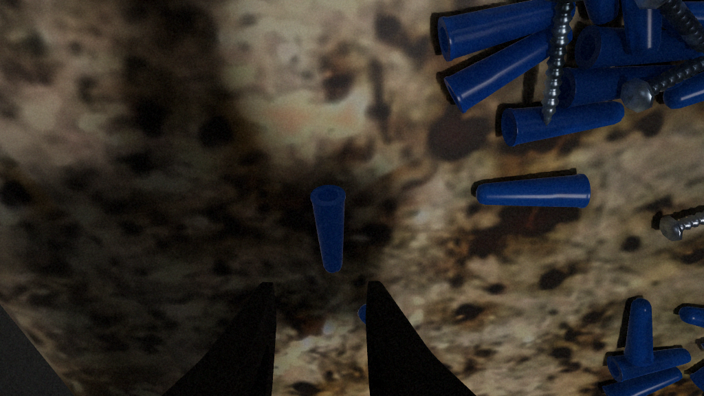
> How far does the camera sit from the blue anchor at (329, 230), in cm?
Approx. 11.8 centimeters
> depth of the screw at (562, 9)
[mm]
Approx. 88 millimeters
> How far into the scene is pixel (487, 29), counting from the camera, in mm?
Approx. 90 millimeters
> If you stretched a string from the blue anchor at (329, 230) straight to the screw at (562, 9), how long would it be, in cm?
Approx. 7.4 centimeters
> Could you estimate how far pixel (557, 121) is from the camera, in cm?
Approx. 10.3 centimeters
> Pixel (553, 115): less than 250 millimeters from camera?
Yes
